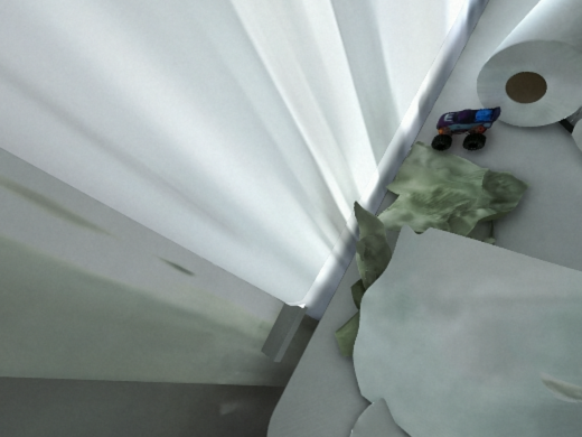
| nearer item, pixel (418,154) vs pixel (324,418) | pixel (324,418) |
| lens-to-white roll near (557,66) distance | 37.7 cm |
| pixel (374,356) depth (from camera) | 33.3 cm |
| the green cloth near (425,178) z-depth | 46.8 cm |
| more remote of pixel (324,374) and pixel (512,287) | pixel (324,374) |
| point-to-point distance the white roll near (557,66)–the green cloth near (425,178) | 16.9 cm |
